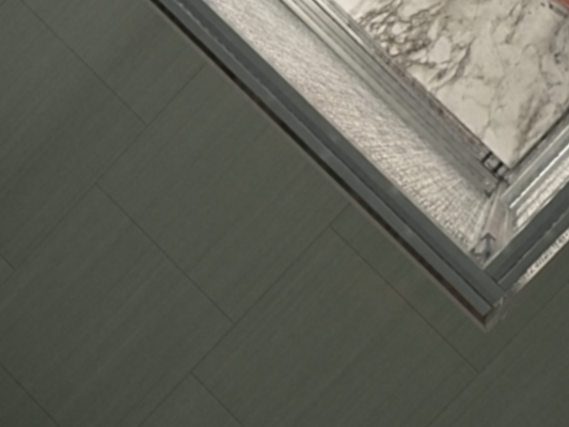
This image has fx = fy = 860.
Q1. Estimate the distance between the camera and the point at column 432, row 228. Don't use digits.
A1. seven hundred sixty-five millimetres

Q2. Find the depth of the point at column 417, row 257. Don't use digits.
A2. eight hundred sixteen millimetres

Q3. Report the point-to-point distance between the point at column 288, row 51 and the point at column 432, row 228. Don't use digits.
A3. three hundred ninety-eight millimetres

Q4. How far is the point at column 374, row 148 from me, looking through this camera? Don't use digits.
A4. nine hundred fifty-five millimetres

